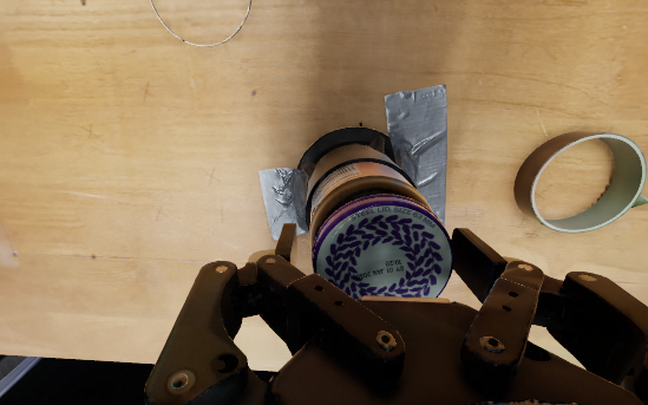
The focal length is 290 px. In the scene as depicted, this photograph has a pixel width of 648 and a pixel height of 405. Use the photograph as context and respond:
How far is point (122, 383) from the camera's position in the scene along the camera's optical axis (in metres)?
0.568

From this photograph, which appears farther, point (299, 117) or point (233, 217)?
point (233, 217)

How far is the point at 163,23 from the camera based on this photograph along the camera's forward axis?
0.216 meters

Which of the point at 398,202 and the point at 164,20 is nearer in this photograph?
the point at 398,202

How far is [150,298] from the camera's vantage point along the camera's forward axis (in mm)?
301

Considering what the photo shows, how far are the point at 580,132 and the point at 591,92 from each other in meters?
0.033

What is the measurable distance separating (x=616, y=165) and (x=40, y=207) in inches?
20.71

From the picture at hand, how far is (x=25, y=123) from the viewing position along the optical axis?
239mm

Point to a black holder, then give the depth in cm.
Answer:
[314, 156], 24.9 cm

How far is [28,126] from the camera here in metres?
0.240

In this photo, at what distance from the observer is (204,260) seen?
0.287 meters

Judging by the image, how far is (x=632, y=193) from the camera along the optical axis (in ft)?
0.802

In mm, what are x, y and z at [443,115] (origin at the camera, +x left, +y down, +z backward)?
(-96, -71, -245)

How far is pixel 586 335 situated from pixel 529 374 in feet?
0.161

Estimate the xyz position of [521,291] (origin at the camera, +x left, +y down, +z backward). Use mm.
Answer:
(-62, 29, -95)

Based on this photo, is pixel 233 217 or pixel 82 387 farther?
pixel 82 387

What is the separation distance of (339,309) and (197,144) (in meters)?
0.220

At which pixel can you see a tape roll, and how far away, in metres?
[607,207], 0.258 metres

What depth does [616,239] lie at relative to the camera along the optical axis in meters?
0.284
